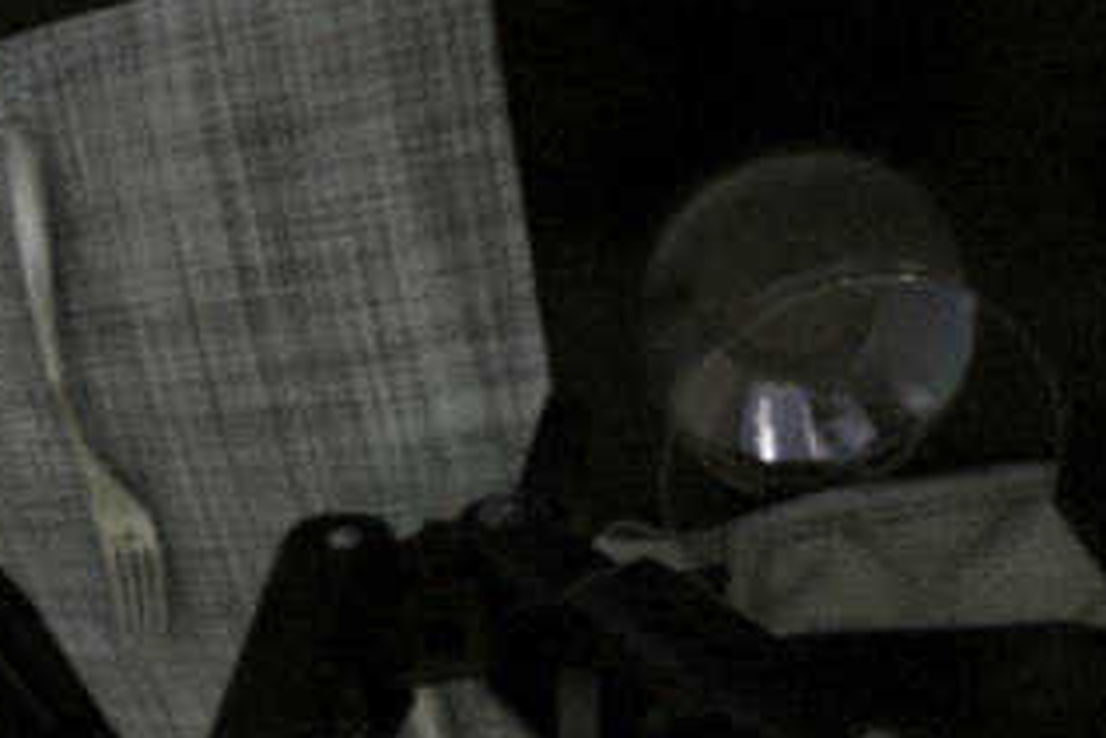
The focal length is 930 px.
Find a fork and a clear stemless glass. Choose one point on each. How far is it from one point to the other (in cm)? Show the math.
Fork: pixel (120, 526), depth ≈ 27.9 cm
Clear stemless glass: pixel (834, 435), depth ≈ 23.9 cm
Gap across the image ≈ 22.8 cm
Depth gap = 27.9 − 23.9 = 4.0 cm
Total distance = √(gap across the image² + depth gap²) = √(22.8² + 4.0²) = 23.1 cm
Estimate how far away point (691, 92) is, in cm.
23.1
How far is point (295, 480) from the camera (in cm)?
27.3
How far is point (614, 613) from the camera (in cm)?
8.7
